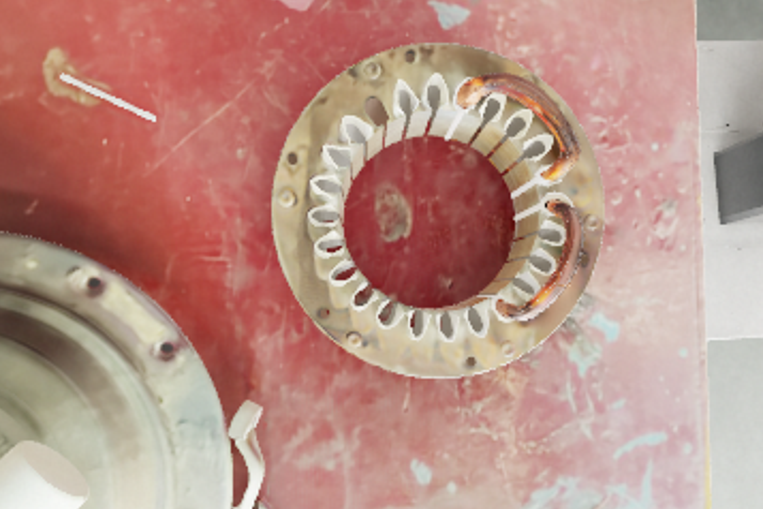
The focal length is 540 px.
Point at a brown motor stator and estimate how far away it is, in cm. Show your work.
Location: (411, 86)
Opposite edges: (438, 43), (438, 378)
Size in the image = 378 - 43 = 335 px
True size ≈ 14.4 cm
Depth = focal length · true size / size in the image = 540 · 14.4 / 335 = 23.2 cm
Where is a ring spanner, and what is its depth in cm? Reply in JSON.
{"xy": [238, 430], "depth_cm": 23.9}
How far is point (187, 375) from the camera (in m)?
0.219
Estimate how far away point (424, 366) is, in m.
0.232
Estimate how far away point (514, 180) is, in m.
0.258
